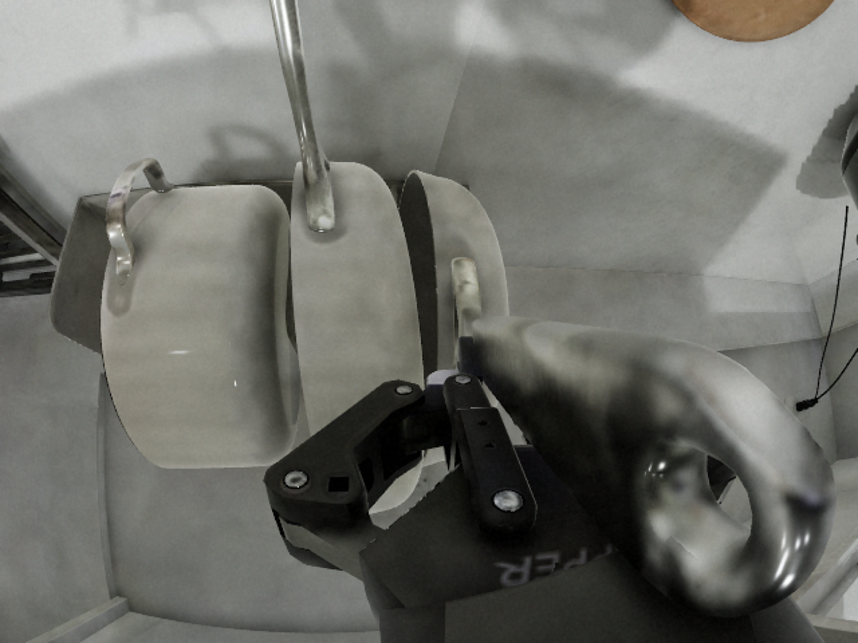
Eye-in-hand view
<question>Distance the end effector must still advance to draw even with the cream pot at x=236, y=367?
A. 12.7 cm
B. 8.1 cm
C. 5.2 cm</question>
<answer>C.</answer>
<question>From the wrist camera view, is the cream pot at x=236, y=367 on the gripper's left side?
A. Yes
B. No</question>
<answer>A.</answer>
